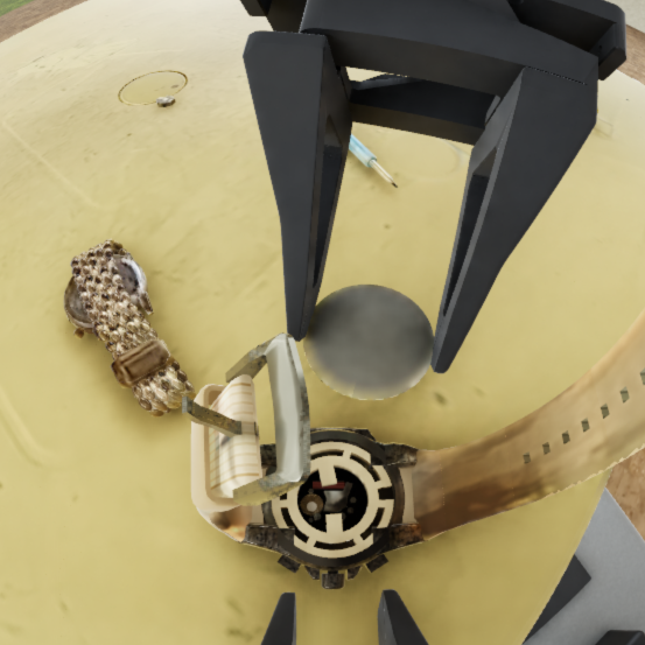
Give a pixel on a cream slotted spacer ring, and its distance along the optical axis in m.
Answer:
[314,537], 0.117 m

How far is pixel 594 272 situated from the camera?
18.4 cm

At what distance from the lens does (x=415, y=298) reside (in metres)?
0.175

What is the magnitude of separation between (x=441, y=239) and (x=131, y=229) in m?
0.142

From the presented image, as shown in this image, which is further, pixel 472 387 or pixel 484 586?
pixel 472 387

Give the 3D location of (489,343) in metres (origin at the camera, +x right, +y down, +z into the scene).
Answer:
(0.064, 0.009, 0.164)

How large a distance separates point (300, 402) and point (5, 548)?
0.136 m

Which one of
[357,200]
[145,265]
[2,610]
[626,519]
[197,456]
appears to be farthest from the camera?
[626,519]

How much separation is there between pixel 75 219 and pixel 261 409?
0.456 feet

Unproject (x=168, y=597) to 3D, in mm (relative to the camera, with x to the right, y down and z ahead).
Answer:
(-46, 85, 114)

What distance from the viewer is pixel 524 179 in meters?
0.089

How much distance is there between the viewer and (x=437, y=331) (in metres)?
0.126

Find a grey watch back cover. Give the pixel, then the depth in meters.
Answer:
[392,353], 0.126 meters

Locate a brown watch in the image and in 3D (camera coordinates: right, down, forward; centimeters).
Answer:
[103,310], at (-8.1, -0.3, 15.3)

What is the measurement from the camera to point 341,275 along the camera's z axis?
18.0 cm

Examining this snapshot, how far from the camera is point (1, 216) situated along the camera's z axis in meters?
0.200

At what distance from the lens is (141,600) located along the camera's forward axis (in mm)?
113

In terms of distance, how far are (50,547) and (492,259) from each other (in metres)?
0.159

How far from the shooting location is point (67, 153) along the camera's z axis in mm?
228

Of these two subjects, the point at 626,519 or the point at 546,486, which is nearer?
the point at 546,486
